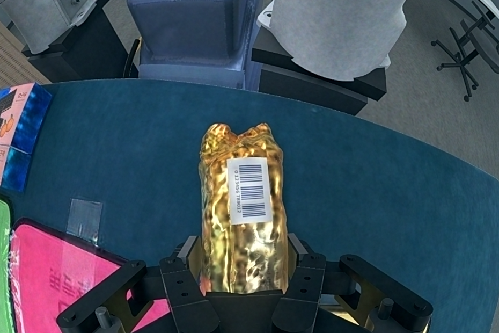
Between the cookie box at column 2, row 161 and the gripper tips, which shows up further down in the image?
The gripper tips are further down in the image.
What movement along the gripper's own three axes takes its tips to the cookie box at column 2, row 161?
You'd move 320 millimetres to the left, 75 millimetres up and 39 millimetres forward.
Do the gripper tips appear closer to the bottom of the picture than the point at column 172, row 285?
No.
